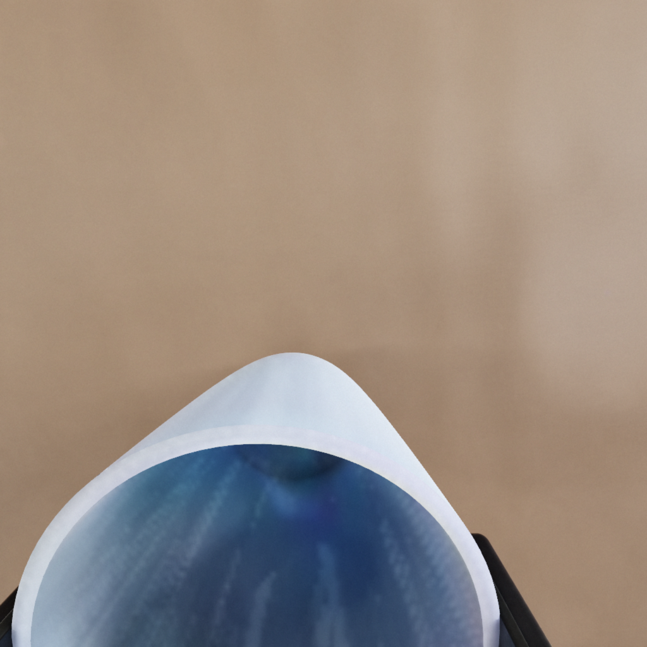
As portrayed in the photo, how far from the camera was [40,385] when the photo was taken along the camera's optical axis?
211mm

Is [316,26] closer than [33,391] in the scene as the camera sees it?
Yes

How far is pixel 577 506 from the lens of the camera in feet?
0.77

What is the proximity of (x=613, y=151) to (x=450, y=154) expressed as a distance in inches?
3.40

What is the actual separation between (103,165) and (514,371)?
24.3cm

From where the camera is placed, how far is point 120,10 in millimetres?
185

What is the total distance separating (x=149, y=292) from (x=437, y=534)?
0.18 metres

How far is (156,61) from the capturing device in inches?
7.43

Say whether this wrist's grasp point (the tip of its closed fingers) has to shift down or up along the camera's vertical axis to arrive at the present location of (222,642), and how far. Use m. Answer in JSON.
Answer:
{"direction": "down", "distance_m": 0.026}

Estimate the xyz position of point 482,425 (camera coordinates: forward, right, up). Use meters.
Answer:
(0.225, 0.091, -0.059)

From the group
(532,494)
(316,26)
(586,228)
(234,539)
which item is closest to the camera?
(234,539)

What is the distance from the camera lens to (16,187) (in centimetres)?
19.5

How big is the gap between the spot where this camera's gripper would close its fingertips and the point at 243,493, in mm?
56

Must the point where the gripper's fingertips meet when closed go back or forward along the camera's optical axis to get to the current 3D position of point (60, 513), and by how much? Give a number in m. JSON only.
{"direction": "back", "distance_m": 0.038}

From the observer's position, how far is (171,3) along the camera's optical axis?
7.29 inches

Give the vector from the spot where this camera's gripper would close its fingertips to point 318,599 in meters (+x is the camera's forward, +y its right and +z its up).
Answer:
(0.015, 0.009, -0.025)

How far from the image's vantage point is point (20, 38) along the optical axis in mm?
185

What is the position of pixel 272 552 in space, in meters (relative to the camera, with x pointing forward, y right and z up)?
(0.129, -0.017, -0.076)

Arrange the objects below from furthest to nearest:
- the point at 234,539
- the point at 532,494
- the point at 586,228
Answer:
the point at 532,494, the point at 586,228, the point at 234,539

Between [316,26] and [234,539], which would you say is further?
[316,26]

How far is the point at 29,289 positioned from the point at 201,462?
14.6 centimetres

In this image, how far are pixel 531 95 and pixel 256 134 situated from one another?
0.460ft

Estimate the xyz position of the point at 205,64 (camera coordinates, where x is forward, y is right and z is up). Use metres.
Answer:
(0.190, -0.057, 0.126)

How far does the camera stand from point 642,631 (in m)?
0.25

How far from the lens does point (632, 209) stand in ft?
0.69

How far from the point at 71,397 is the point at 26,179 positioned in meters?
0.11
